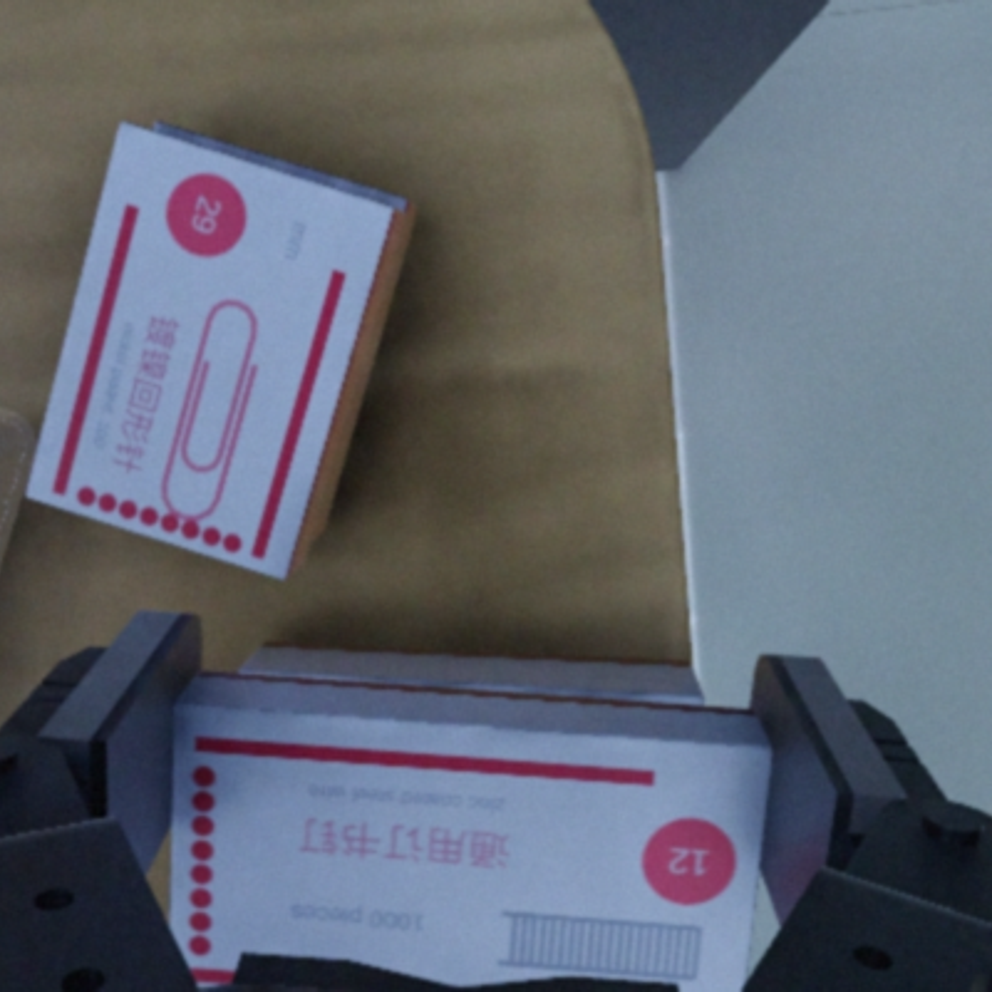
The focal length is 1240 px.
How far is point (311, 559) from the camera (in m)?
0.197
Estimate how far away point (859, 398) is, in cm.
112.2
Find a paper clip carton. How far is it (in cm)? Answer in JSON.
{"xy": [197, 239], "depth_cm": 16.3}
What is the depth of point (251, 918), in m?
0.145
